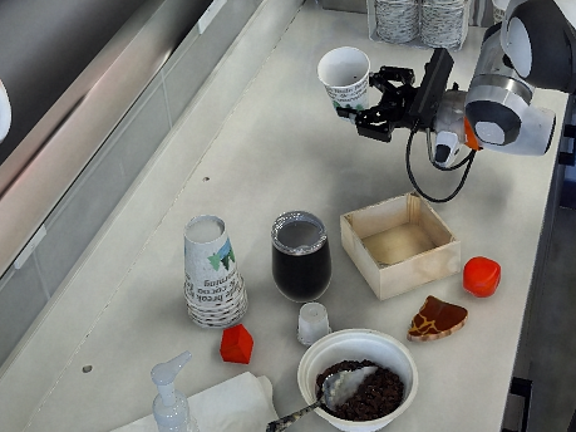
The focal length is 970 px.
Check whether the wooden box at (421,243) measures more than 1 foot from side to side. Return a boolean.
false

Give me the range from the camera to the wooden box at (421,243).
4.9 feet

